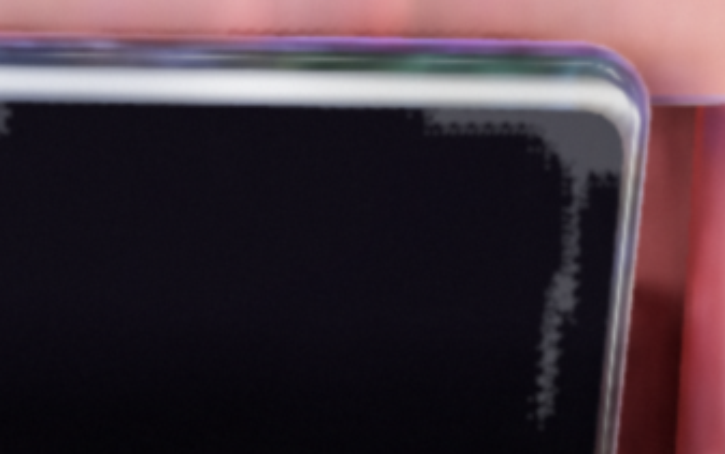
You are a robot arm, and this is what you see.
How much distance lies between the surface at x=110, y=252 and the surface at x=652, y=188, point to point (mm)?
Around 58 mm.
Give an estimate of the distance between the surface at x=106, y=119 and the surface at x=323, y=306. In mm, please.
Around 23 mm.
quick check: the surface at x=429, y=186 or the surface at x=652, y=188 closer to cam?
The surface at x=429, y=186.
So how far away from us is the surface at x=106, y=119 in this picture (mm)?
Around 114 mm.
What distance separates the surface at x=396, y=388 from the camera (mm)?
Around 121 mm.
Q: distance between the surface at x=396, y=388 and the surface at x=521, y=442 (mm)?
Around 12 mm.
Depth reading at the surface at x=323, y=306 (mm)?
Around 119 mm.
